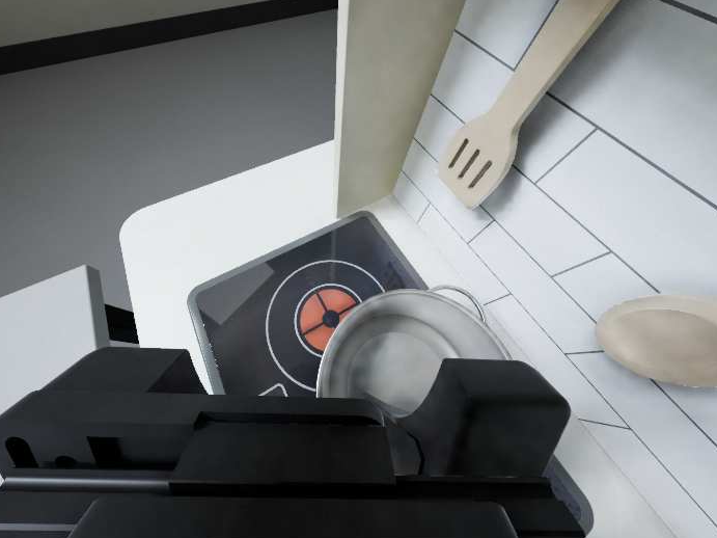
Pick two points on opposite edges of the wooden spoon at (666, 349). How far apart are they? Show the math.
Physical span ≈ 3.9 cm
Opposite edges: (666, 293), (666, 382)
Span in the image = 382 - 293 = 89 px
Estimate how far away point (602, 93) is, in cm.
10.3
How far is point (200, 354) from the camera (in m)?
0.19
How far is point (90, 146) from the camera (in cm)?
103.0
